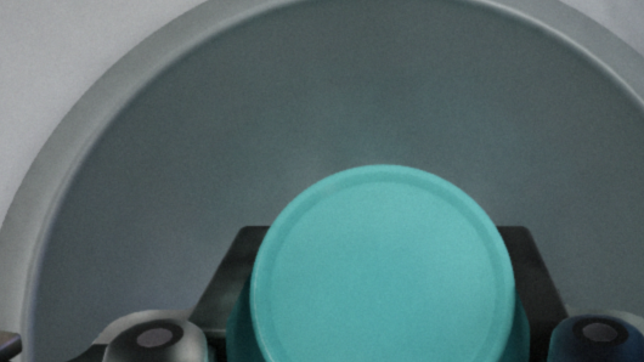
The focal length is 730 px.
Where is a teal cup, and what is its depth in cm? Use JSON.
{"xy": [334, 286], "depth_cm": 11.0}
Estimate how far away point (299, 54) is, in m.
0.205
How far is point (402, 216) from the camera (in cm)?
11.5
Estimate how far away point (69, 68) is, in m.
0.184
